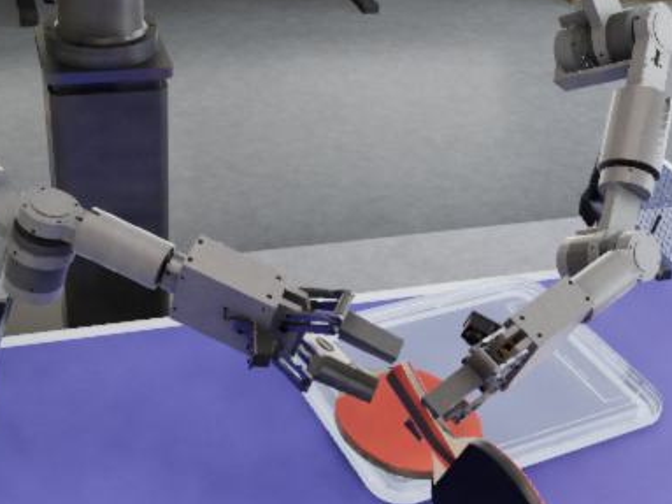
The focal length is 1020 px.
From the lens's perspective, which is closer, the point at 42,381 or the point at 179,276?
the point at 179,276

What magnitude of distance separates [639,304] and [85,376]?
29.27 inches

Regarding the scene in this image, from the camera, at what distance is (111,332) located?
1241mm

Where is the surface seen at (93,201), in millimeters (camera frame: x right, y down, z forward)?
(-302, -63, 1264)

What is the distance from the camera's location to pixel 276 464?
108.2 cm

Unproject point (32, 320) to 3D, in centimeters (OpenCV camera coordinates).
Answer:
(-52.5, 11.9, 174.4)

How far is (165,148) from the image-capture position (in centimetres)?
126.1

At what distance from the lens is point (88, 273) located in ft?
4.329

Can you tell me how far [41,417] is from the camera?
1.109 m

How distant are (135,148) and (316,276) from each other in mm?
1466

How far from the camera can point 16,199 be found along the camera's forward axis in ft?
3.274

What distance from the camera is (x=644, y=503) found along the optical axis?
3.556ft

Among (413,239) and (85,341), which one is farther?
(413,239)

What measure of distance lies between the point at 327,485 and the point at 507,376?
22.4 cm

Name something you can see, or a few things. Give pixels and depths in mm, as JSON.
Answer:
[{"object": "table tennis paddle", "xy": [495, 490], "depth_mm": 853}]

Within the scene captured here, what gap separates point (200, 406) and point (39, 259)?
11.46 inches

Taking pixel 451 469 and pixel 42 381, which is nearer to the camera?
pixel 451 469

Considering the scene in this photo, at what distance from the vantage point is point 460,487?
35.36 inches
